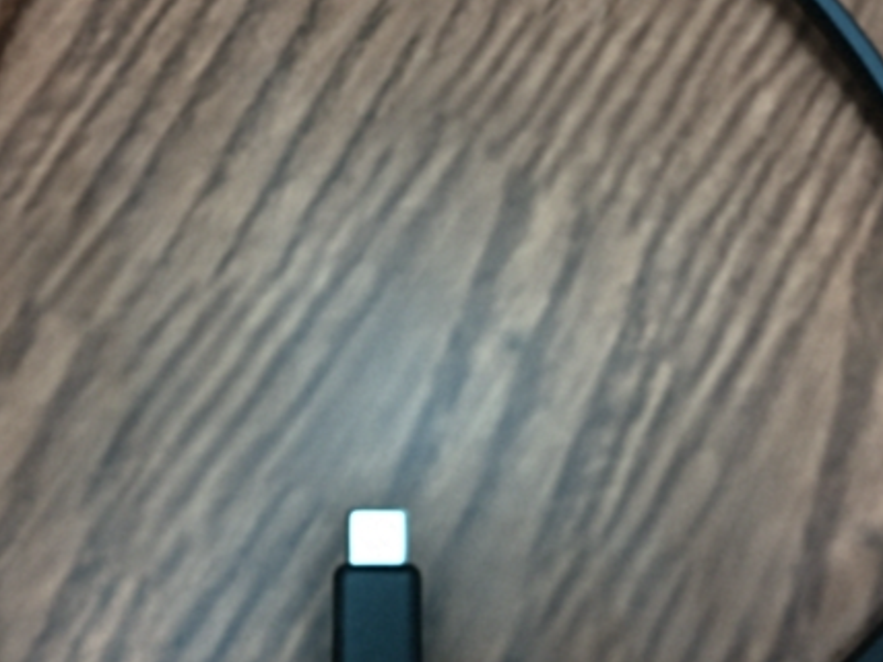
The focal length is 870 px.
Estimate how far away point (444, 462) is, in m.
0.12
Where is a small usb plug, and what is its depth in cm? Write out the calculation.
Position in the image: (376, 623)
Edge pixels: (330, 660), (422, 660)
Apparent span = 422 - 330 = 92 px
Actual span ≈ 1.1 cm
Distance = focal length · actual span / apparent span = 870 · 1.1 / 92 = 10.4 cm
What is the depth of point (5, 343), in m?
0.12
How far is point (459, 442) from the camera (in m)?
0.12
